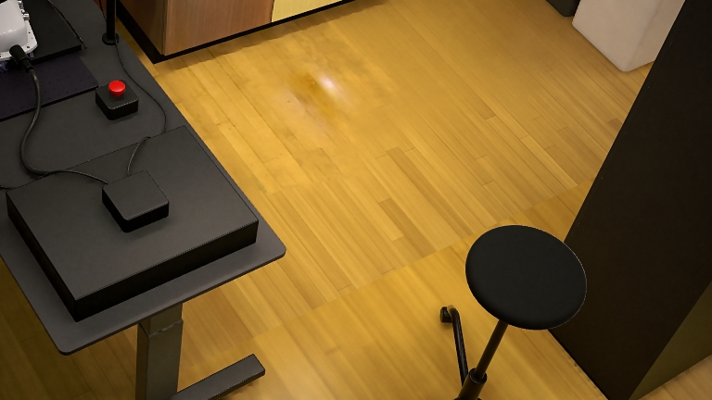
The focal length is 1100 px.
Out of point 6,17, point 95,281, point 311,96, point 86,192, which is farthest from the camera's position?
point 311,96

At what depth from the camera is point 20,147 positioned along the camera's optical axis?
2761mm

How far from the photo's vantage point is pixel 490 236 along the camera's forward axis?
2889 millimetres

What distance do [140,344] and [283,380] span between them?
0.585m

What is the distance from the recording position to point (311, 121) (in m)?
4.132

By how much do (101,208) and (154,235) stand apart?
145 millimetres

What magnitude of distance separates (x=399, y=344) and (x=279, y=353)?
39.0 centimetres

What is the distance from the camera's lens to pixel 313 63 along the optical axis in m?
4.340

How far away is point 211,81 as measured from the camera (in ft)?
13.719

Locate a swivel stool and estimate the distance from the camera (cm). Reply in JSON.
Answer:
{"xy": [490, 275], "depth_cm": 280.5}

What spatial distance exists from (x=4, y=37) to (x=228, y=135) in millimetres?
1242

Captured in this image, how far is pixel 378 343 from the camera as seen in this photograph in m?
3.543

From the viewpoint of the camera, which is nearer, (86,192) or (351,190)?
(86,192)

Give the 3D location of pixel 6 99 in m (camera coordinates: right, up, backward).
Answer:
(-0.905, 0.261, -2.862)

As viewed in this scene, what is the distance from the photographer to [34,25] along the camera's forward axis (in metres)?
3.022

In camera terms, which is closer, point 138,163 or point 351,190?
point 138,163

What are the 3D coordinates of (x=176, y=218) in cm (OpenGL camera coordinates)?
(-42.3, -4.5, -260.3)

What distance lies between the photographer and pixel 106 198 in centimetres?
256.2
